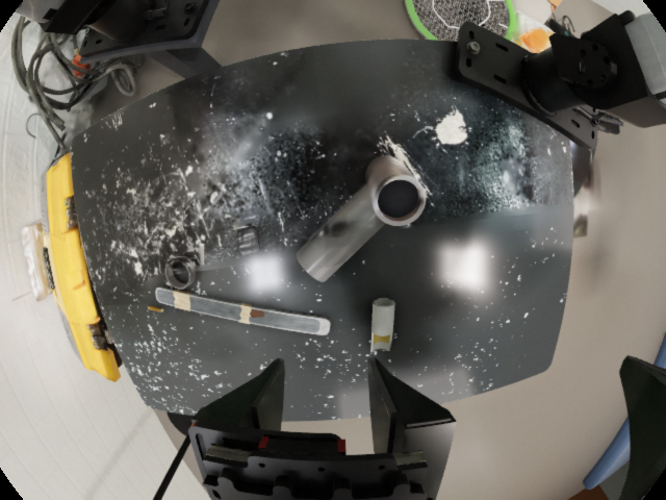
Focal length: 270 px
Q: What's the distance to the long flat gray bar at 188,303 from the camera position?
A: 10.4 inches
Q: From the camera, how far is the gray cable coil at 97,77?
A: 11.6 inches
Q: From the camera, how far is the gray pipe ring at 172,282?
A: 10.0 inches
Q: quick check: the short hollow cylinder at 379,316 or the green electric swatter racket at 511,24 closer to cam?
A: the short hollow cylinder
Q: What's the z-distance of the surface at 248,192 from the camera?
A: 9.5 inches
Q: Please identify which of the surface at 235,84 and the surface at 411,331 is nearest the camera.
A: the surface at 235,84
Q: Could you estimate how far the surface at 367,348 is from the camera?
A: 10.9 inches
